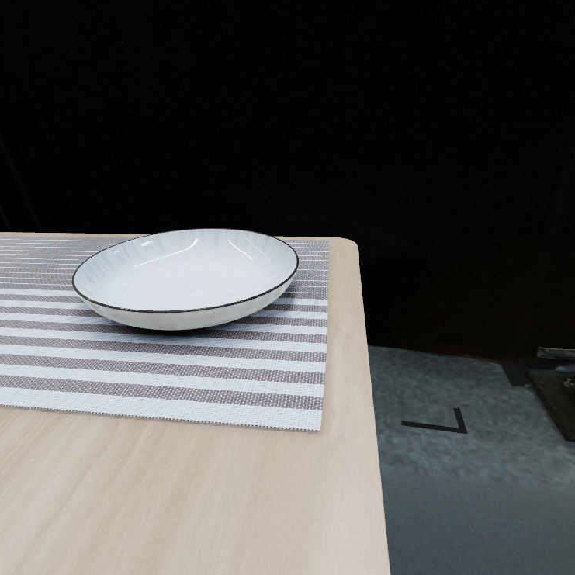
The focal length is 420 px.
**Please compare the spot at (213, 91) and the white bowl at (135, 283) and say which is nearer to the camera.
A: the spot at (213, 91)
B: the white bowl at (135, 283)**
B

**Estimate, in the real 3D scene, the distance from the spot at (4, 115) to the white bowl at (135, 283).
A: 2.636 m
B: 1.449 m**
B

**Is the spot at (4, 115) nearer than 0.6 m to the camera or not?
A: No
B: Yes**
A

**Which has the lower depth value, the spot at (304, 337) or the spot at (122, 132)?
A: the spot at (122, 132)
B: the spot at (304, 337)**
B

